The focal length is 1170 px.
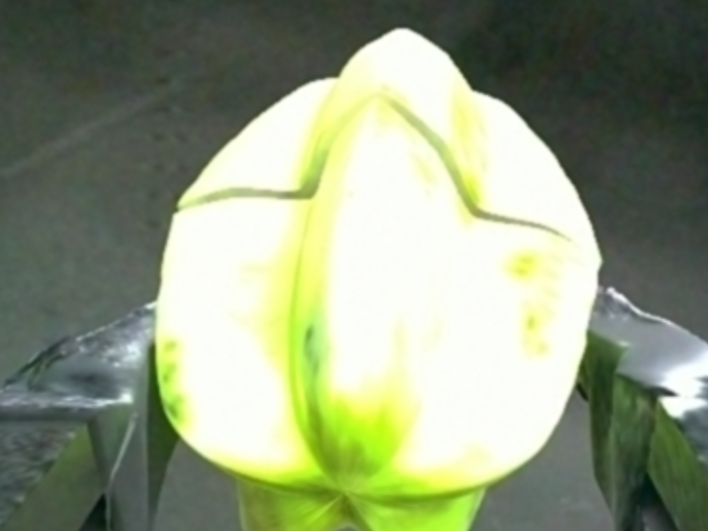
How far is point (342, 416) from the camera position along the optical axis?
4.26 inches

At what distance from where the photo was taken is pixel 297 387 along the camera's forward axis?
11.4 cm

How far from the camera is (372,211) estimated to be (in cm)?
11.5

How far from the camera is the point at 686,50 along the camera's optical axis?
1.015 feet

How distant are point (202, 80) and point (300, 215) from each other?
0.18 metres

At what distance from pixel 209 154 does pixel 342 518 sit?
0.18 metres

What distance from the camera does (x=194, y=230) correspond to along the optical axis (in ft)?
0.44

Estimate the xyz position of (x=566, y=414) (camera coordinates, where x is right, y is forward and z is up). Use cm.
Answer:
(4.3, 23.5, -3.0)

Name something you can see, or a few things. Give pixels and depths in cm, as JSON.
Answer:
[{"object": "green star fruit", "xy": [416, 391], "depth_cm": 11.3}]

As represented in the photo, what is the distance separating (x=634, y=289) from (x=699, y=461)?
0.540 ft

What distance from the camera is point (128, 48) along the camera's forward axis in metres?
0.32

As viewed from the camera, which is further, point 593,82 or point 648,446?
point 593,82

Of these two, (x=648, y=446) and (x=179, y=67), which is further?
(x=179, y=67)

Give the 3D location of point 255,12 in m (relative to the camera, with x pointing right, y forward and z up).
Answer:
(-0.027, 0.325, 0.070)

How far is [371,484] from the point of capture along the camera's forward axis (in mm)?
114

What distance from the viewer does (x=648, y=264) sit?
261 millimetres

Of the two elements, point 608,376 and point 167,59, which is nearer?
point 608,376
